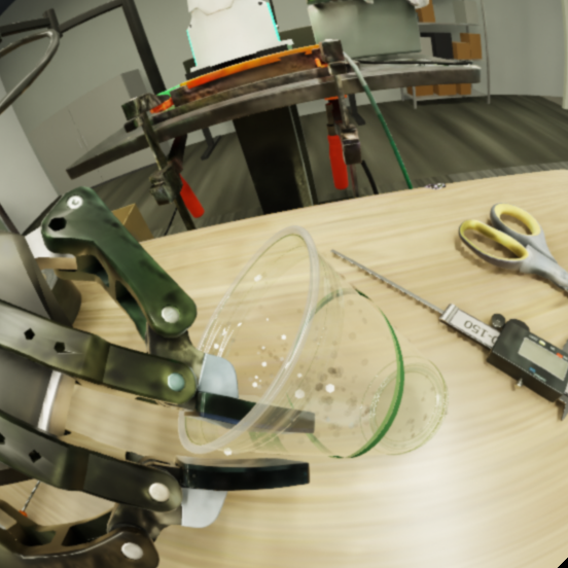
[request] In this picture, how far from the camera is the clear plastic cup near (273, 327)? In cm, please. No need to be exact.
[reply] 15 cm.
[request] depth of the scissors near (531, 247)
In cm, please. No need to be exact.
[reply] 19 cm.
[request] Q: distance between the clear plastic cup near (273, 327) and the orange spirit level near (272, 69)? In cm, please. No need to be exact.
[reply] 32 cm.
[request] Who is nearer to the camera, the orange spirit level near (272, 69) or the surface at (480, 323)?
[reply] The surface at (480, 323).
[request] does the digital calipers near (540, 364) exceed 7 cm in distance from the camera
[reply] Yep.
[request] Is the surface at (475, 472) or is the grey-green box near (371, 23) the farther one from the camera?
[reply] The grey-green box near (371, 23).
[request] Can you tell me whether the surface at (506, 200) or the surface at (238, 84) is closer to the camera?
[reply] The surface at (506, 200).
